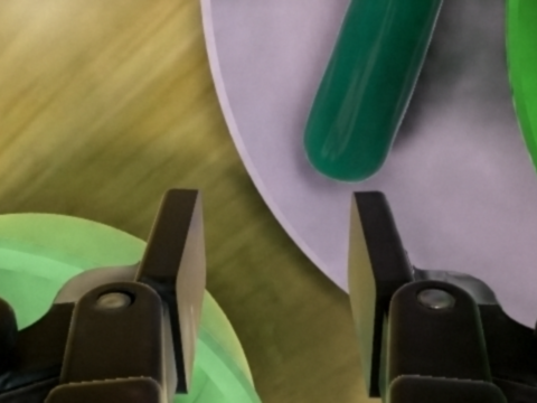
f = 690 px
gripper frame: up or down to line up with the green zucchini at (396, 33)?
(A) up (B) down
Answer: A
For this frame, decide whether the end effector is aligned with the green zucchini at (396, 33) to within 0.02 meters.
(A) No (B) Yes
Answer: A
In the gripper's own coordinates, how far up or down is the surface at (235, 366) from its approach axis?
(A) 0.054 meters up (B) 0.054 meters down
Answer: B
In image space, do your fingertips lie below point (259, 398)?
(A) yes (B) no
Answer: B
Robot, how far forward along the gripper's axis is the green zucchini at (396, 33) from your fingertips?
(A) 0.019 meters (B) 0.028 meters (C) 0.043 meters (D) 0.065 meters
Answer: C
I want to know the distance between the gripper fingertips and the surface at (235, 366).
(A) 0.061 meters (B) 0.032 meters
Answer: A
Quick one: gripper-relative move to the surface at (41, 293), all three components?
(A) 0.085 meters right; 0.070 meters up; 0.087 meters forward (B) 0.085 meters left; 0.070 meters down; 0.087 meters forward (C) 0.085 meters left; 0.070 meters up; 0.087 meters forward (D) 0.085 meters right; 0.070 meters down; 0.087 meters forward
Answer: B
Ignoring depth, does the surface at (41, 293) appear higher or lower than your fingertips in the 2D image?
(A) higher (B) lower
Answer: B
